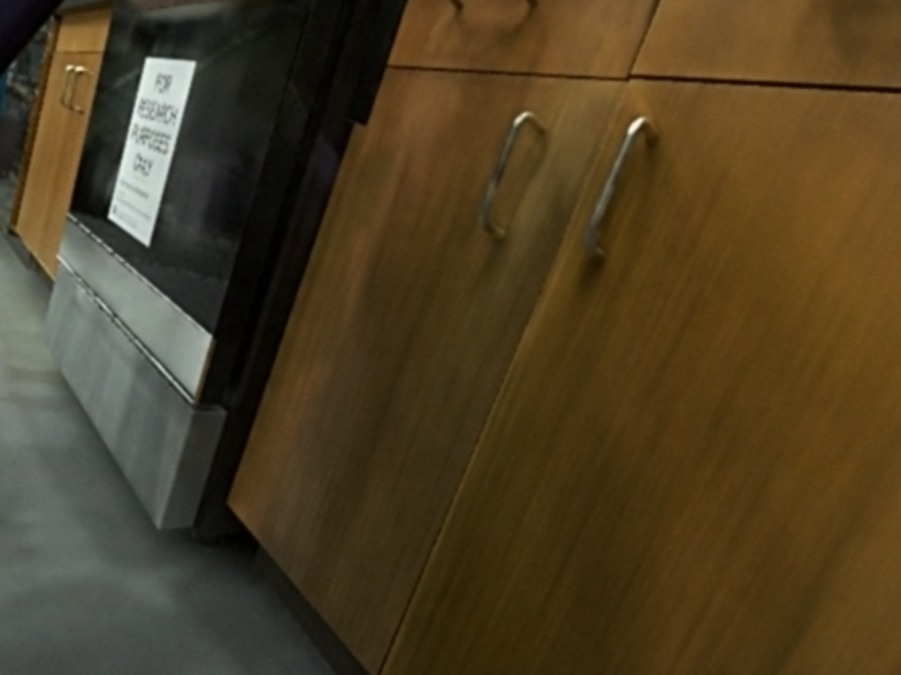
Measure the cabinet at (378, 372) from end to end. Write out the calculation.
Physical size ≈ 59.3 cm
Endpoints: (292, 579), (503, 74)
Size in pixels = √((503 − 292)² + (579 − 74)²) = 547 px
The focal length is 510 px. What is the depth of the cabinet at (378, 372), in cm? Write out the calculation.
Distance = focal length × physical size / size in pixels = 510 × 59.3 / 547 = 55.3 cm
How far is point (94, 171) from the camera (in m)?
0.988
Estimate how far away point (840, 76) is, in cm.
32.1
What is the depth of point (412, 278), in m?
0.540
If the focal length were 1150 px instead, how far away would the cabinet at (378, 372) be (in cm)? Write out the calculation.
Distance = focal length × physical size / size in pixels = 1150 × 59.3 / 547 = 124.7 cm
